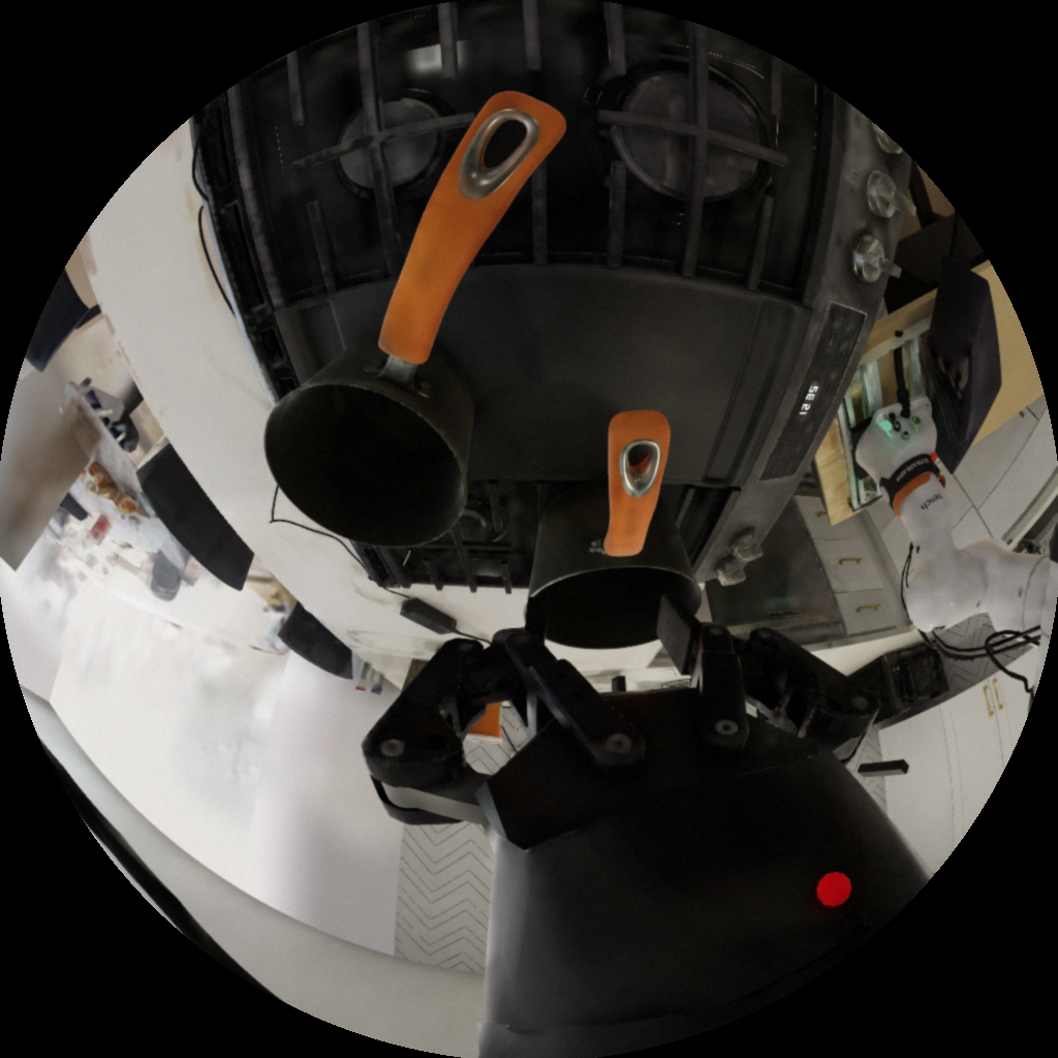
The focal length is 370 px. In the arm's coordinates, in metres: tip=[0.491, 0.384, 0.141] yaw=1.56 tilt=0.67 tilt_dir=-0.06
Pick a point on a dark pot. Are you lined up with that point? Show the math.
Dark pot: pixel (598, 562)
Where the gripper would land, going straight down: (580, 379)
Gap right in the picture ≈ 0.019 m
Gap up in the picture ≈ -0.104 m
Picture right, in the arm's axes = (cos(yaw), sin(yaw)) = (cos(1.56), sin(1.56)) = (0.011, 1.000)
Picture up, in the arm's axes = (-sin(yaw), cos(yaw)) = (-1.000, 0.011)
Move = gap right * picture right + gap up * picture up = 0.019 * (0.011, 1.000) + (-0.104) * (-1.000, 0.011) = (0.104, 0.018) m
Target = tip + move = (0.491, 0.384) + (0.104, 0.018) = (0.595, 0.402) m
Distance to move = sqrt(0.104^2 + 0.018^2) = 0.106 m
Lined up (within 0.02 m)? 0.106 >= 0.02, so no
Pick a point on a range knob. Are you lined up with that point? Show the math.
Range knob: pixel (859, 277)
Where the gripper would land, going straight down: (580, 379)
Gap right in the picture ≈ 0.278 m
Gap up in the picture ≈ 0.157 m
Picture right, in the arm's axes = (cos(yaw), sin(yaw)) = (cos(1.56), sin(1.56)) = (0.011, 1.000)
Picture up, in the arm's axes = (-sin(yaw), cos(yaw)) = (-1.000, 0.011)
Move = gap right * picture right + gap up * picture up = 0.278 * (0.011, 1.000) + 0.157 * (-1.000, 0.011) = (-0.154, 0.280) m
Target = tip + move = (0.491, 0.384) + (-0.154, 0.280) = (0.337, 0.664) m
Distance to move = sqrt((-0.154)^2 + 0.280^2) = 0.320 m
Lined up (within 0.02 m)? 0.320 >= 0.02, so no
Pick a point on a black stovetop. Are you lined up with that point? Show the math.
Black stovetop: pixel (802, 296)
Where the gripper would land, going straight down: (580, 379)
Gap right in the picture ≈ 0.195 m
Gap up in the picture ≈ 0.116 m
Picture right, in the arm's axes = (cos(yaw), sin(yaw)) = (cos(1.56), sin(1.56)) = (0.011, 1.000)
Picture up, in the arm's axes = (-sin(yaw), cos(yaw)) = (-1.000, 0.011)
Move = gap right * picture right + gap up * picture up = 0.195 * (0.011, 1.000) + 0.116 * (-1.000, 0.011) = (-0.114, 0.196) m
Target = tip + move = (0.491, 0.384) + (-0.114, 0.196) = (0.377, 0.580) m
Distance to move = sqrt((-0.114)^2 + 0.196^2) = 0.227 m
Lined up (within 0.02 m)? 0.227 >= 0.02, so no
